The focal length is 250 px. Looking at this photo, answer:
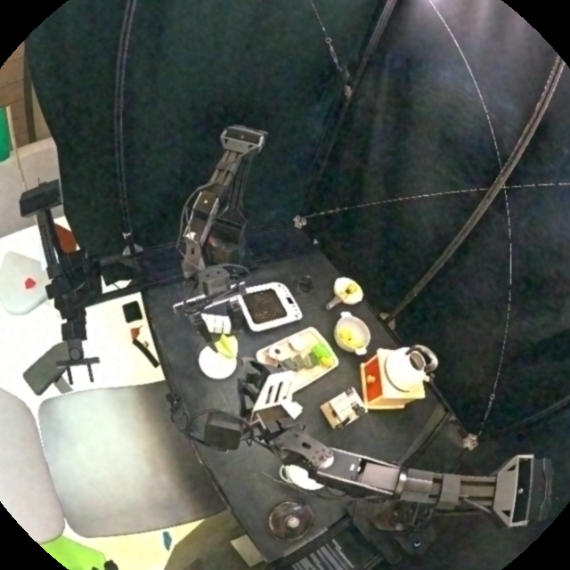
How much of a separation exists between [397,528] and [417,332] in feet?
2.052

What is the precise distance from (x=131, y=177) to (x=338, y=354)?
82.6 centimetres

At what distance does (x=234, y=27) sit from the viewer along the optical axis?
1.241 feet

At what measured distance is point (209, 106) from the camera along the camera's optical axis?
1.818 ft

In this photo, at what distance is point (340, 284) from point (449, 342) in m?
0.459

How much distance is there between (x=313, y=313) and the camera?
818 millimetres

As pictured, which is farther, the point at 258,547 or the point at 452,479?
the point at 258,547

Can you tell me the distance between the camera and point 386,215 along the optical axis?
765 millimetres

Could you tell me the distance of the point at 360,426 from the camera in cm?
59.3

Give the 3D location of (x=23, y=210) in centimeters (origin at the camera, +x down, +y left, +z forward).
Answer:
(-15.2, 53.3, 28.1)

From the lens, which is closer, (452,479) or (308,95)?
(452,479)

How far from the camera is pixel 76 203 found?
57.3 cm

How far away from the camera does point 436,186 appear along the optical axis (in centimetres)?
58.3

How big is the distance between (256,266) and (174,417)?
0.554 m

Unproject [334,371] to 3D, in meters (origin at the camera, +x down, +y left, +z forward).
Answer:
(0.258, -0.147, 0.692)

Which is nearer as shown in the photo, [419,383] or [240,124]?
[419,383]

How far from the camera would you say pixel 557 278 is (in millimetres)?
339
